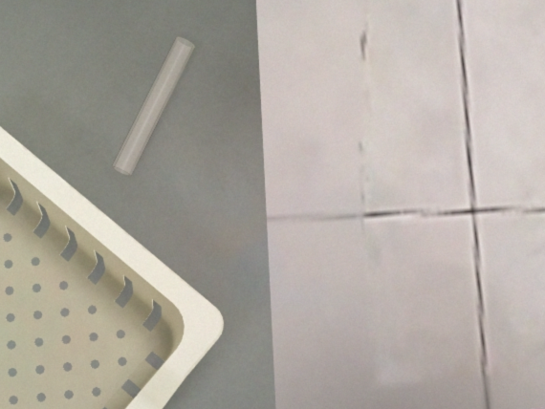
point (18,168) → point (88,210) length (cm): 4.3
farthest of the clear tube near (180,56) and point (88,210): clear tube near (180,56)
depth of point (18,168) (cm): 59.3
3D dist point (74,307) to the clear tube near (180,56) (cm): 16.0
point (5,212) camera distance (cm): 66.9
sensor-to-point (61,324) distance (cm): 65.7
